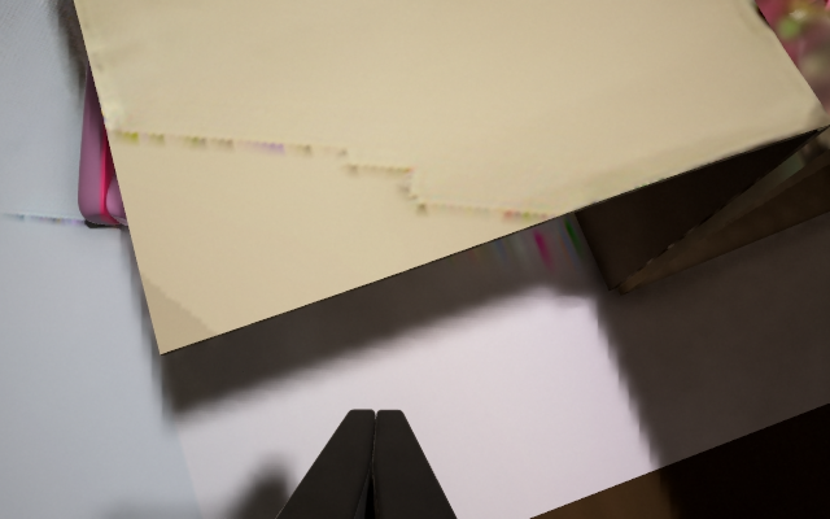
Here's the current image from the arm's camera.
> For the TCP to reach pixel [746, 39], what translation is needed in the TCP frame? Answer in a sentence.
2.8 in to the right, 1.8 in up and 2.4 in forward to get there.
> sideways offset pixel [634, 122] vs gripper
Tell me briefly.
Best guess: 1.9 in to the right.
> Give me the in-plane correction for aiming the gripper at pixel [432, 25]. Answer in a sentence.
Correction is 0.4 in to the right and 1.9 in up.
> vertical gripper-frame offset to pixel [634, 122]? Answer in a sentence.
I'd say 1.3 in up.
